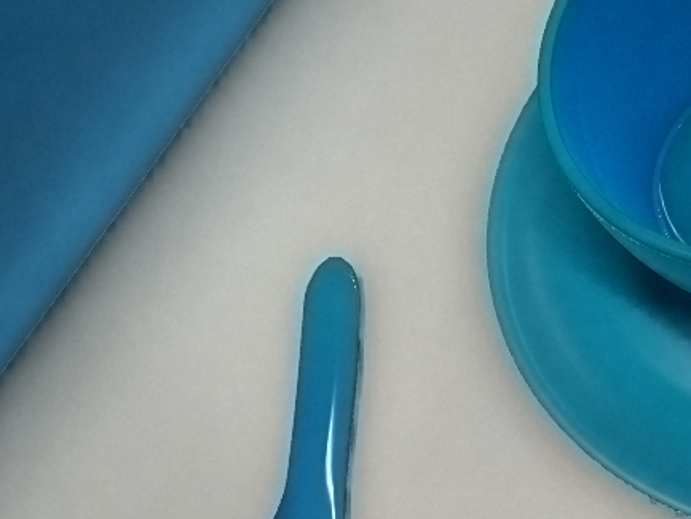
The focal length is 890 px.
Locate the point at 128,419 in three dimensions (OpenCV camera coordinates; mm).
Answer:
(-47, 34, 187)

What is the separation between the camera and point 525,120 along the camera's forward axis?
0.158 meters

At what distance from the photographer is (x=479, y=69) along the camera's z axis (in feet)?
0.588

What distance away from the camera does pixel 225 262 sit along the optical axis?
0.191 metres

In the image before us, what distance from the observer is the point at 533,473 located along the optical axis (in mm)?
145

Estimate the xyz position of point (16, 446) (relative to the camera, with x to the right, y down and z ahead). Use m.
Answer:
(-0.075, 0.043, 0.199)

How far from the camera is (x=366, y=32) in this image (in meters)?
0.196

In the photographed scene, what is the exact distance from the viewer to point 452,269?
0.166 m

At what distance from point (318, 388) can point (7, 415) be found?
0.277 feet

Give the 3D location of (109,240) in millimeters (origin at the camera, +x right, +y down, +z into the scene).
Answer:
(-55, -4, 209)

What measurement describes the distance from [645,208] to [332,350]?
6.1 cm

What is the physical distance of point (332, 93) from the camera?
194 millimetres

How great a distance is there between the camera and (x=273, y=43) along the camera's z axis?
207 mm

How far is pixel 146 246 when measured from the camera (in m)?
0.203
